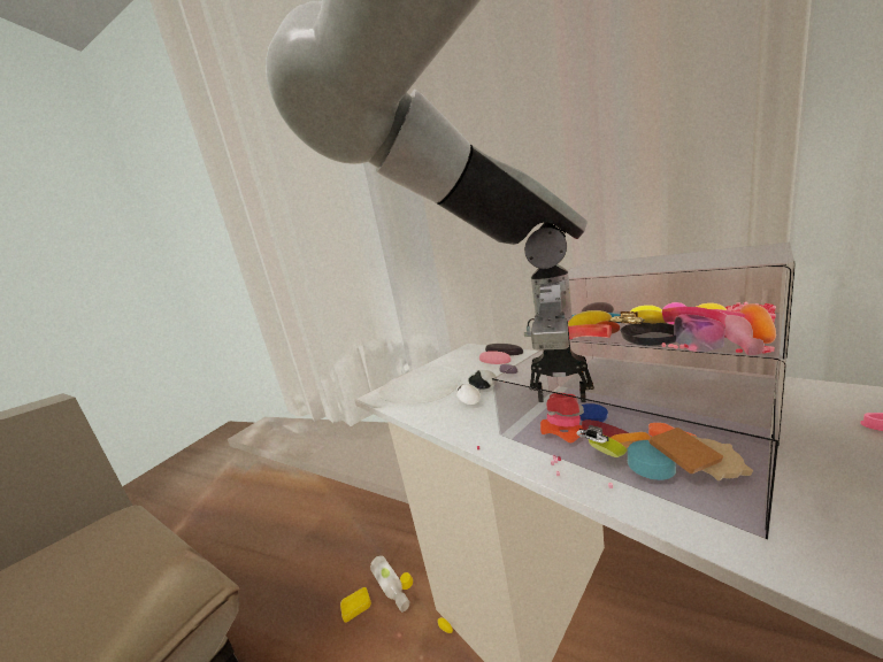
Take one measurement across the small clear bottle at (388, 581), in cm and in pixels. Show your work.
Real size ≈ 18.6 cm
Opposite edges: (374, 557), (406, 610)
Apparent size = √((406 − 374)² + (610 − 557)²) = 62 px
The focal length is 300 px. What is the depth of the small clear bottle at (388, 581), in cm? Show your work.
Depth = focal length × real size ÷ apparent size = 300 × 18.6 ÷ 62 = 90.0 cm
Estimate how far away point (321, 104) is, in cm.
27.7
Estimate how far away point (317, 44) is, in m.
0.245
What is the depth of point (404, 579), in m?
0.947
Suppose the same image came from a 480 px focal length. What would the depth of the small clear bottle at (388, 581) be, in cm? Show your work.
Depth = focal length × real size ÷ apparent size = 480 × 18.6 ÷ 62 = 144.0 cm
